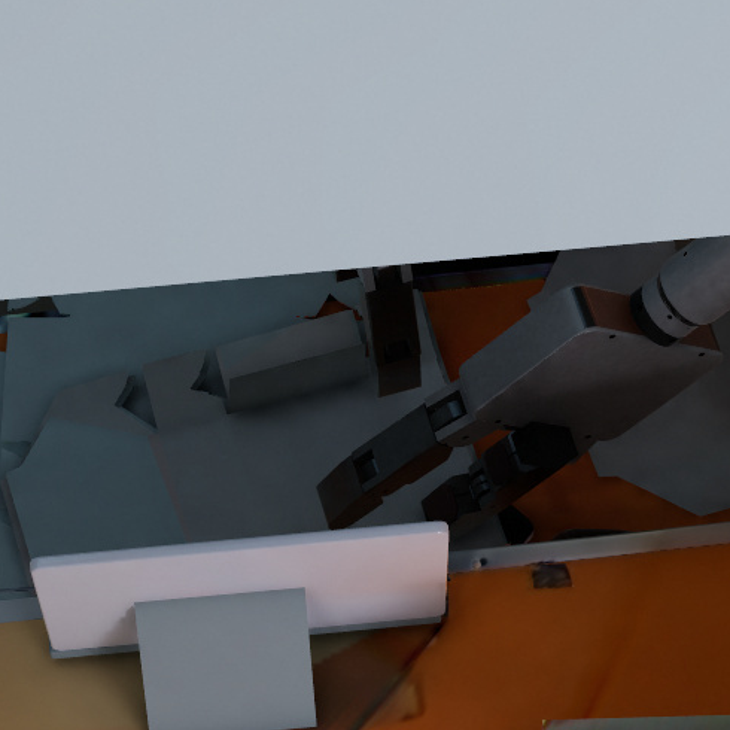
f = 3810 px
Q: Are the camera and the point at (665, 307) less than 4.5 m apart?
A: Yep.
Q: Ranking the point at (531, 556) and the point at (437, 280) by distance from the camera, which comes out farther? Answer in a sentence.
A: As for the point at (531, 556) and the point at (437, 280), the farther away is the point at (437, 280).
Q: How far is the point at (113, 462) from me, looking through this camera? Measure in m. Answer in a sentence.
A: The distance between the lens and the point at (113, 462) is 2.92 m.
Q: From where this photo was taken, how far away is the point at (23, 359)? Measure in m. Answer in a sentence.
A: The distance between the camera and the point at (23, 359) comes out to 2.98 m.
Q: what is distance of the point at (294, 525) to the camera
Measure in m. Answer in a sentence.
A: In camera coordinates, the point at (294, 525) has a depth of 2.90 m.
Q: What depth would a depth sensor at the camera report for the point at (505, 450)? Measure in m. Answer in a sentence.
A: Looking through the camera, the point at (505, 450) is about 2.83 m away.
